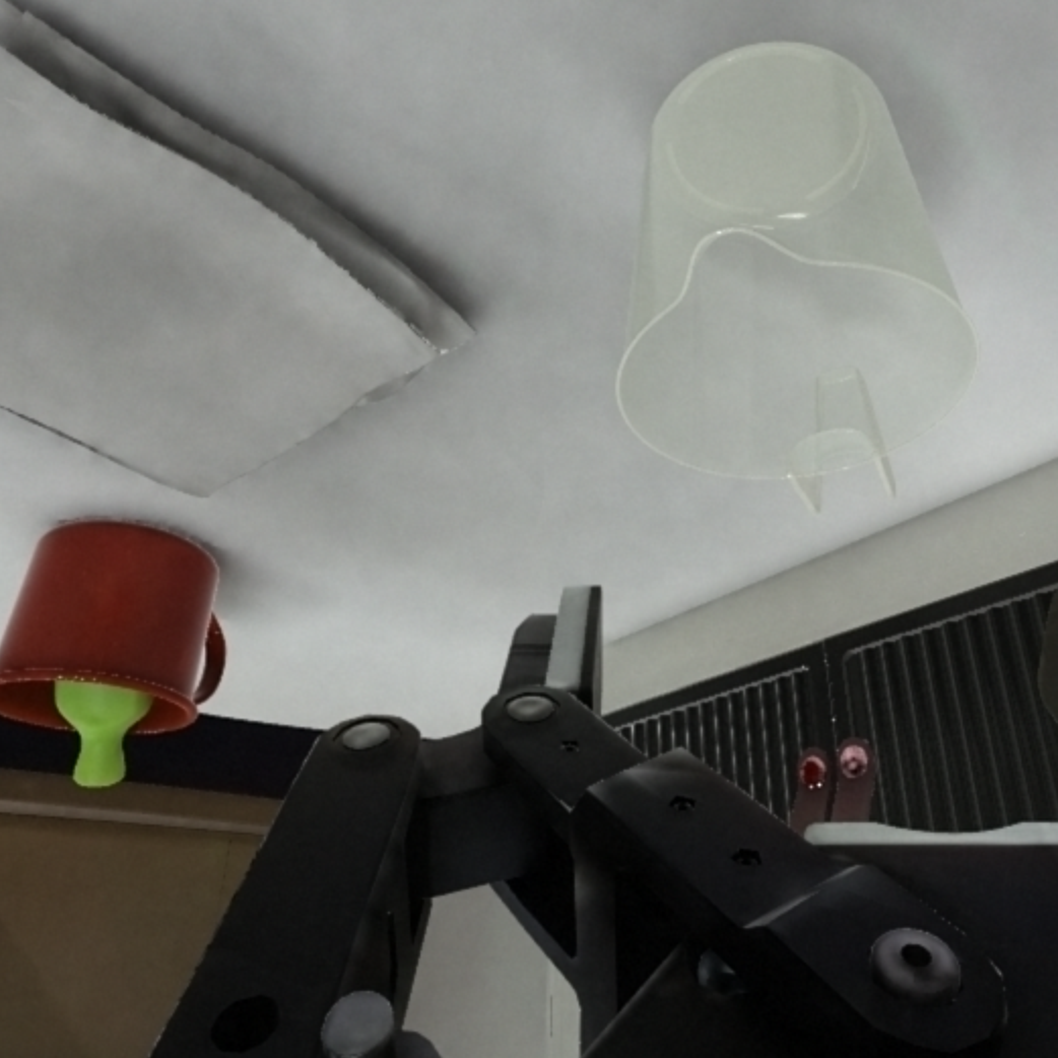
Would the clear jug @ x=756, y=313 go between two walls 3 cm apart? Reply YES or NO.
NO.
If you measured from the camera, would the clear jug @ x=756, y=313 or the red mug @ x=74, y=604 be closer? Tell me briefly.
The clear jug, I think.
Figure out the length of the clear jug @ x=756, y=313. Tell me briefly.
11 cm or so.
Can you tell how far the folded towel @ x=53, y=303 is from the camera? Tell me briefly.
Around 28 cm.
